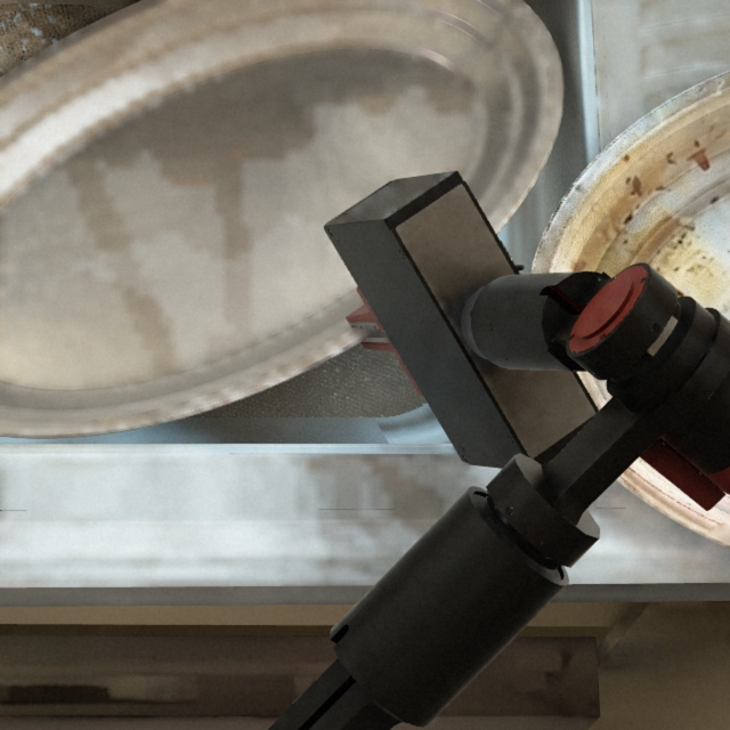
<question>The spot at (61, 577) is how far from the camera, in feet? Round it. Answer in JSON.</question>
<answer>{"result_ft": 5}</answer>
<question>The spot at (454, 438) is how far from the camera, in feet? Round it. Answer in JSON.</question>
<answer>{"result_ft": 5}</answer>
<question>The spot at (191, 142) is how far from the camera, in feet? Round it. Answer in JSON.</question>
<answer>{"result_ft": 5}</answer>
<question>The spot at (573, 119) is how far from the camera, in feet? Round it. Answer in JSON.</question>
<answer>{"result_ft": 5}</answer>
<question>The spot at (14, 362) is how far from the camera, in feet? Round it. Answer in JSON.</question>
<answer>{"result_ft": 5}</answer>
